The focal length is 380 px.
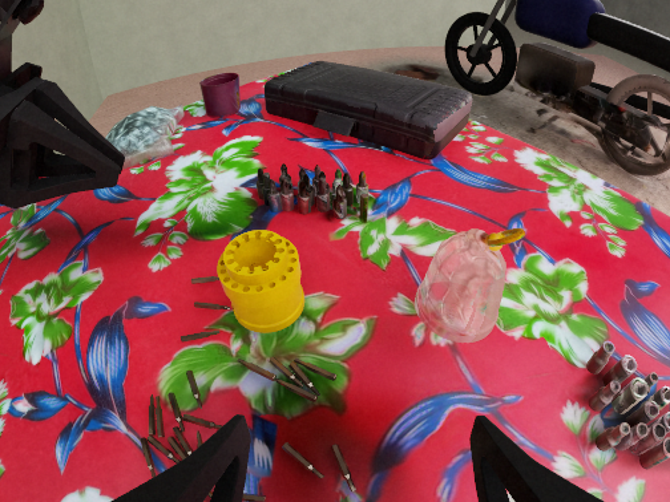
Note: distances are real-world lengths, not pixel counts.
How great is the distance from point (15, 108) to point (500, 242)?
279 mm

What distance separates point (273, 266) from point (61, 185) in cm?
14.7

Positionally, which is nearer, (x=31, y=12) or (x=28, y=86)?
(x=31, y=12)

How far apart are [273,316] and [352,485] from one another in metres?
0.109

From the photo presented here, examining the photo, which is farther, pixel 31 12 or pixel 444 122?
pixel 444 122

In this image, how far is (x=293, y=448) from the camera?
0.179m

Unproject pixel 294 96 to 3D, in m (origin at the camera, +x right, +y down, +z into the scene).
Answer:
(-0.051, -0.187, 0.432)

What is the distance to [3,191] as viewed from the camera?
0.556ft

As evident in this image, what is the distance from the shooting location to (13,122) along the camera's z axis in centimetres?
14.6

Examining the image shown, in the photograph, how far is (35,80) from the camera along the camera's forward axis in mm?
174

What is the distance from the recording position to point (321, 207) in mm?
322

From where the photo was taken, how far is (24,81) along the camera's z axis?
0.182 m

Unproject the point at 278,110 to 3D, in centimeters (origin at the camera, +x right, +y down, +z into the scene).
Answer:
(-7.5, -18.0, 46.2)

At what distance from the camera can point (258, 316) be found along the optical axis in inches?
8.85

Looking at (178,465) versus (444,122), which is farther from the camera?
(444,122)

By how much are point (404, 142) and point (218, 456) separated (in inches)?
13.67

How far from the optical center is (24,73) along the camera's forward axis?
176mm
